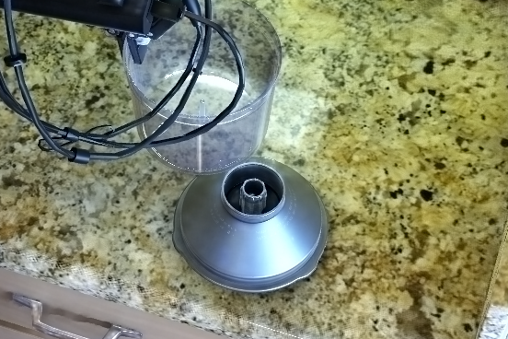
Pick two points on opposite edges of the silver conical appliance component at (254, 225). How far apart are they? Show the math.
True size ≈ 13.7 cm
Edges: (178, 252), (323, 202)
Apparent size = sqrt((323 - 178)^2 + (252 - 202)^2) = 153 px
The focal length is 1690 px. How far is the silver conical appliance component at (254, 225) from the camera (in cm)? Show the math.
Depth = focal length * true size / apparent size = 1690 * 13.7 / 153 = 151.3 cm
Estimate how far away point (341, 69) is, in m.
1.639
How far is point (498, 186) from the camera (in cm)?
157.1
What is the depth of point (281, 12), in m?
1.674
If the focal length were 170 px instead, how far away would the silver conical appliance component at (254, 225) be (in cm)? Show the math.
Depth = focal length * true size / apparent size = 170 * 13.7 / 153 = 15.2 cm
